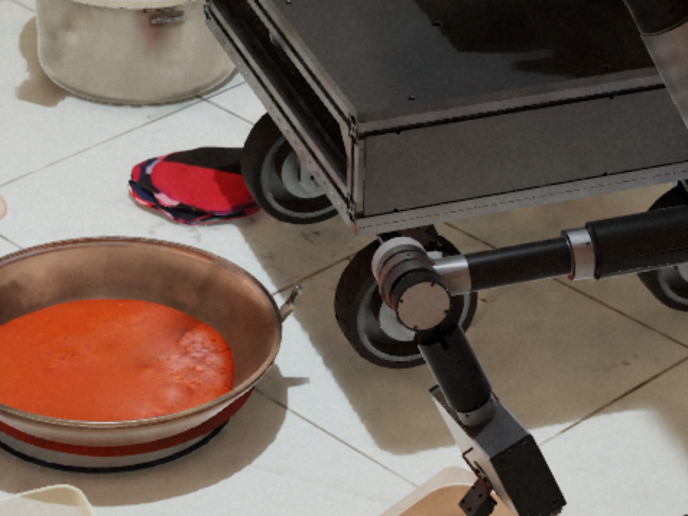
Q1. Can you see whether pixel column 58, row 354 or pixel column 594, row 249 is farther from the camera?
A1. pixel column 58, row 354

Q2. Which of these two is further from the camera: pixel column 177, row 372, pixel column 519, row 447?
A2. pixel column 177, row 372

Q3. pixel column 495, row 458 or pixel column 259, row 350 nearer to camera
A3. pixel column 495, row 458

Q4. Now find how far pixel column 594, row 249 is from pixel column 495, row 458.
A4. 0.21 m

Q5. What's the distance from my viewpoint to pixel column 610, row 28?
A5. 2.71 m

